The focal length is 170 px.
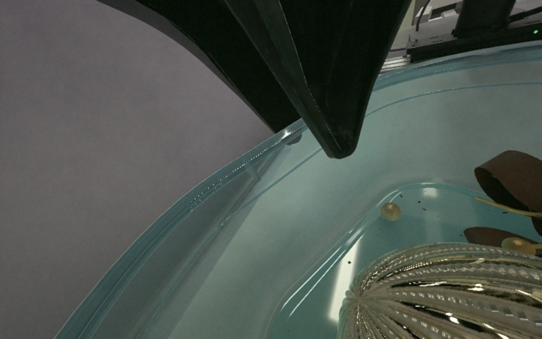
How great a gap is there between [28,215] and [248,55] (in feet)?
0.599

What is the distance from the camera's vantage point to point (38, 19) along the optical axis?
0.375 ft

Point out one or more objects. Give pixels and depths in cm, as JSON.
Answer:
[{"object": "gold bead", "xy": [385, 209], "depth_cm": 12.1}]

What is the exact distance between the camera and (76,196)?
0.138 metres

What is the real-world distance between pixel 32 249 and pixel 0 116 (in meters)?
0.091

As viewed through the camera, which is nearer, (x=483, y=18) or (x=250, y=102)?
(x=250, y=102)

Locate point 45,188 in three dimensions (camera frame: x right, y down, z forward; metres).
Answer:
(-0.162, 0.013, 0.124)

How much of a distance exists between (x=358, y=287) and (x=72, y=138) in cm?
20.5

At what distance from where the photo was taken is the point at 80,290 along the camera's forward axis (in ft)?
0.477

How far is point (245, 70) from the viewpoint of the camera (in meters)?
0.087

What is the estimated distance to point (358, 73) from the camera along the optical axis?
66 mm

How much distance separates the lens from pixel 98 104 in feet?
0.467

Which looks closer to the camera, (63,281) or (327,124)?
(327,124)

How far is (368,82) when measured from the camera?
0.220 ft

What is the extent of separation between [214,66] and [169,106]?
0.447 ft

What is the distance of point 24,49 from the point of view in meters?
0.111

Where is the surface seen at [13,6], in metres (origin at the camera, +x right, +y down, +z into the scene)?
(-0.158, -0.100, 0.106)

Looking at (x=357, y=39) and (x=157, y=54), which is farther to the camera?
(x=157, y=54)
